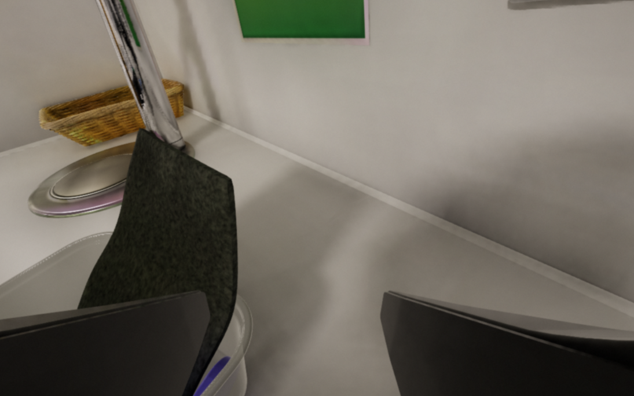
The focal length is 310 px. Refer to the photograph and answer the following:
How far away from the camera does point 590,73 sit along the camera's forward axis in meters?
0.156

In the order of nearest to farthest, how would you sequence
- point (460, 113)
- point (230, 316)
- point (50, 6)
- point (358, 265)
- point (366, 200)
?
1. point (230, 316)
2. point (460, 113)
3. point (358, 265)
4. point (366, 200)
5. point (50, 6)

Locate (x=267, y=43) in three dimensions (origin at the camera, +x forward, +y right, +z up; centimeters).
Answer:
(34.9, -5.6, 17.3)

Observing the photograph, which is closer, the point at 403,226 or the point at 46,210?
the point at 403,226

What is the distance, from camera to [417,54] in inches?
8.65

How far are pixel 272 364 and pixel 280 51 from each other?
300mm

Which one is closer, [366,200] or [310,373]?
[310,373]

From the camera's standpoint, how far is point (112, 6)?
364 mm

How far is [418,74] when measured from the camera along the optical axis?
0.741 feet

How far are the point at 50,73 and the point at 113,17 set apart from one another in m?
0.350

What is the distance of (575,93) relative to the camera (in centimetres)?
16.3

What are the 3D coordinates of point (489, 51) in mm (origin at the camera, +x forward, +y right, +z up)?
(185, 101, 86)

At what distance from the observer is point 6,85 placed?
21.99 inches

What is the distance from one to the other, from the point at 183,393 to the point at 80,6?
74.0 cm

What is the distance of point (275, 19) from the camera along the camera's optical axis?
1.045ft

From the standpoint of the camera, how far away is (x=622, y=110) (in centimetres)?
15.3

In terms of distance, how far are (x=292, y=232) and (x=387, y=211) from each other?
9.1cm
